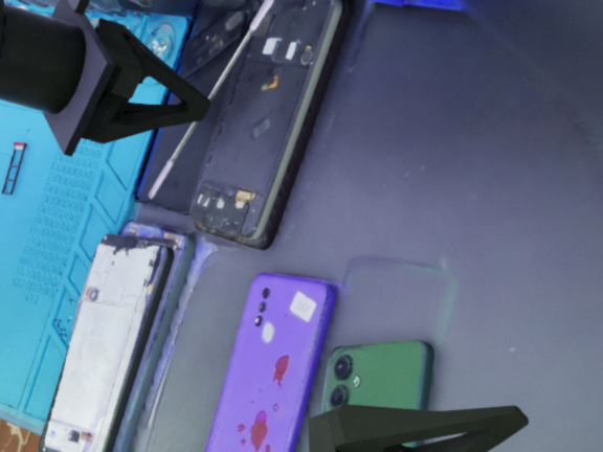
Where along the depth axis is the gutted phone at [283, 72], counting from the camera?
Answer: 4.2ft
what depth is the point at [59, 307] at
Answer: 4.7ft
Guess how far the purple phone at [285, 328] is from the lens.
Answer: 4.0ft
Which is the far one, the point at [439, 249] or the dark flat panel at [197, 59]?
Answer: The dark flat panel at [197, 59]
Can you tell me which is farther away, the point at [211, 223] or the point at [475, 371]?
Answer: The point at [211, 223]
